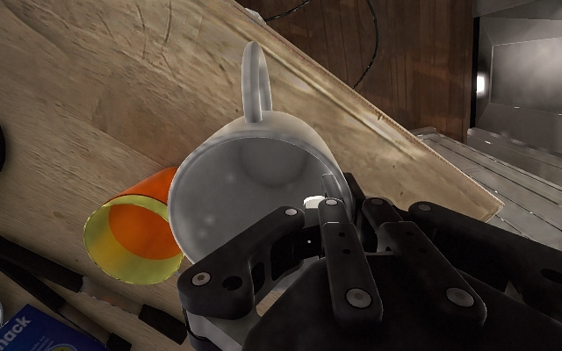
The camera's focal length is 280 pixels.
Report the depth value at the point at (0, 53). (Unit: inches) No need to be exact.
I'd say 10 inches.
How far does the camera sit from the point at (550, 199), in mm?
Approximately 591 millimeters.
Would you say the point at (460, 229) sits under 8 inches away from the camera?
yes
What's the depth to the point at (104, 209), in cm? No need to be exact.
Depth: 22 centimeters.
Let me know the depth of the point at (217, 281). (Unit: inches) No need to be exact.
Depth: 3 inches.
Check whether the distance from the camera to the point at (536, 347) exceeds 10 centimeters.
no
